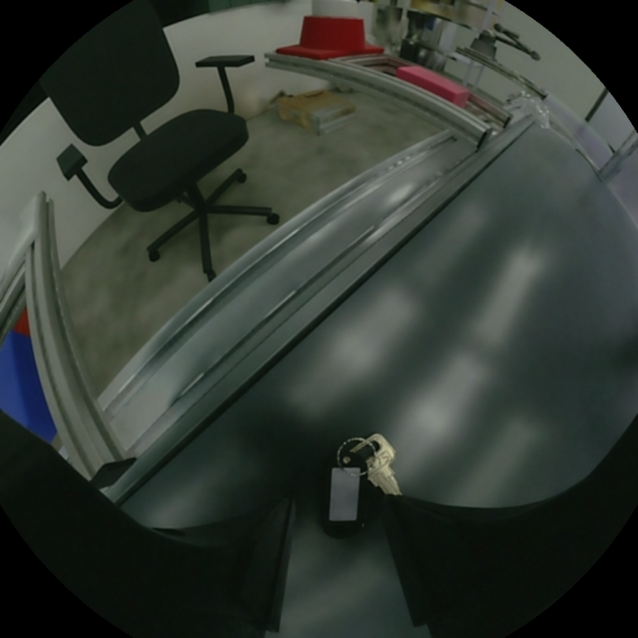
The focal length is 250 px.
[INFO] the point at (399, 248) separation from fingertips: 14.9 cm.
[INFO] hand lateral shift for the point at (32, 336): Left by 22.2 cm.
[INFO] fingertips to the point at (541, 298) along approach axis: 6.4 cm.
[INFO] Wrist image vertical direction from the tool axis for the point at (541, 298): Up.
[INFO] the point at (541, 298) side relative to gripper (left/right): Right.
[INFO] Wrist image vertical direction from the tool axis for the point at (32, 336): Up.
